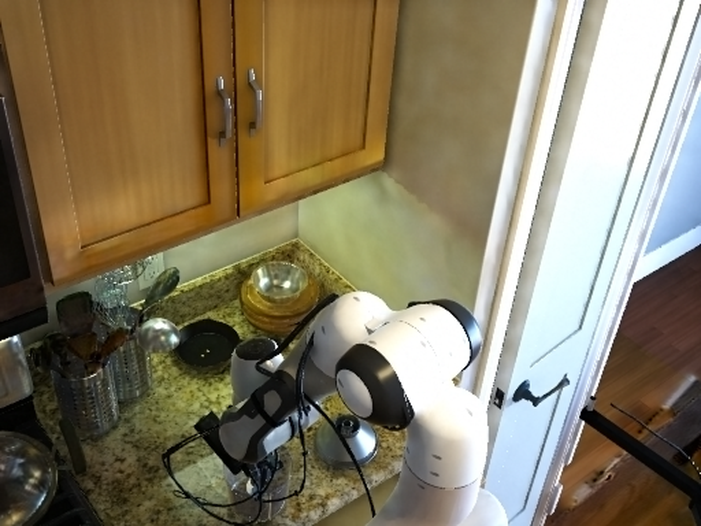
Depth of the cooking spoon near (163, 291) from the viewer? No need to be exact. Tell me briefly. Roughly 1.8m.
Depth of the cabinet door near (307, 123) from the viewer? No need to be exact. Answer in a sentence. The camera is 1.6m from the cabinet door near (307, 123).
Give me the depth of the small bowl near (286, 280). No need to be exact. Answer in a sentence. It's roughly 2.1m from the lens.
